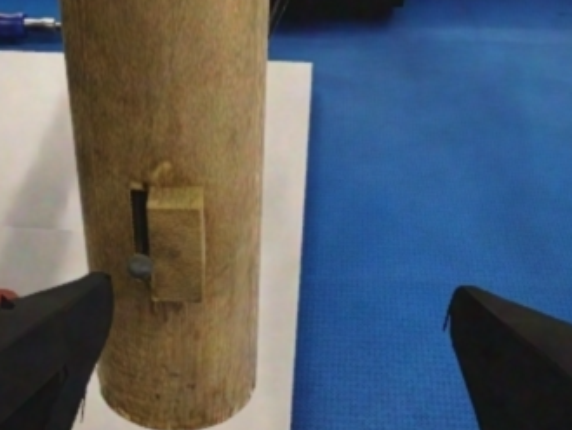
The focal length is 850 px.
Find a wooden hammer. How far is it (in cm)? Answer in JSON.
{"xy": [178, 194], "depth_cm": 17.6}
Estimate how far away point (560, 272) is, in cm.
38.2
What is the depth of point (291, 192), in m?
0.401
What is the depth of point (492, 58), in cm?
56.0
